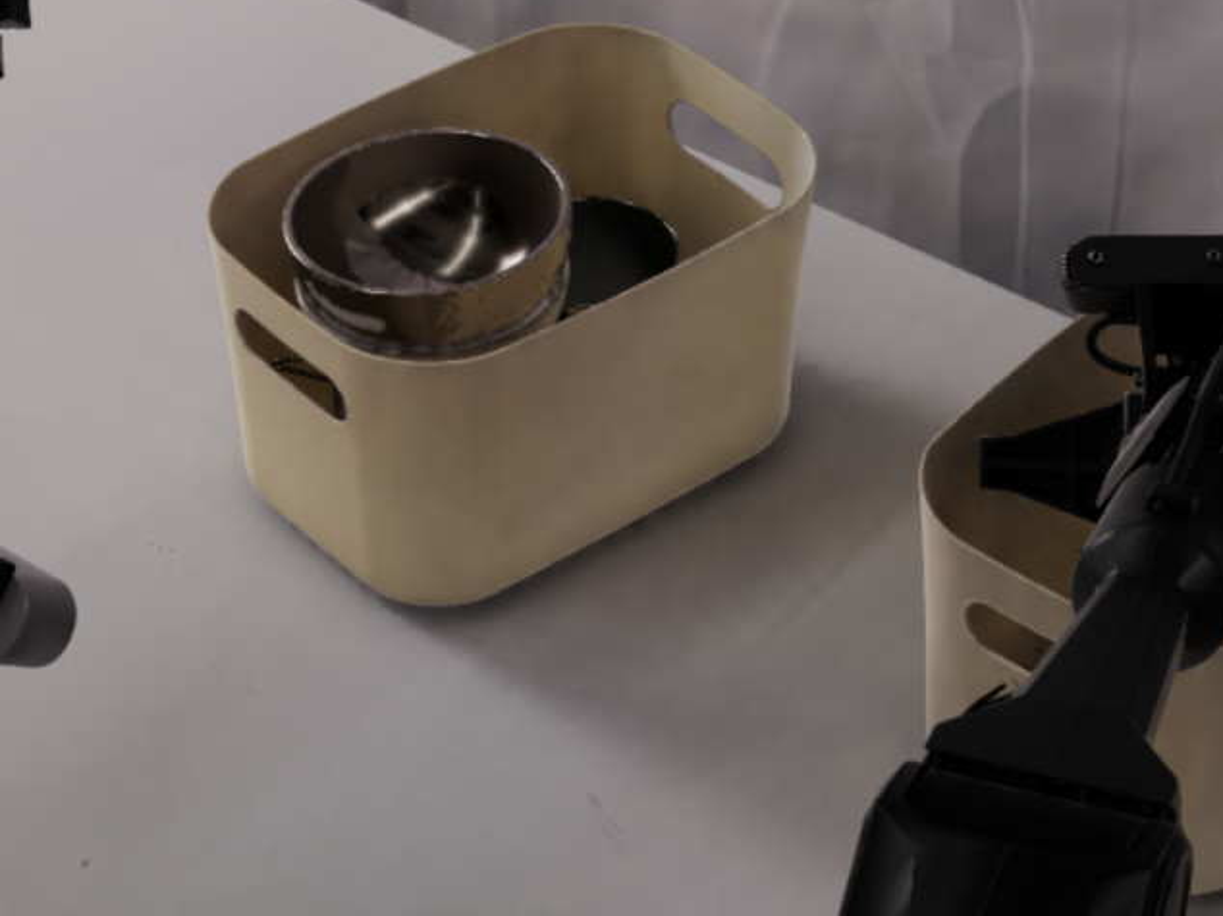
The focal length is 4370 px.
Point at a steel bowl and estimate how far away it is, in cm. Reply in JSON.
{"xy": [471, 274], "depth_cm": 185.9}
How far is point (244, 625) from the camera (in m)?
1.844
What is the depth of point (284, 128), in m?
2.133
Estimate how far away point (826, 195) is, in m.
2.181
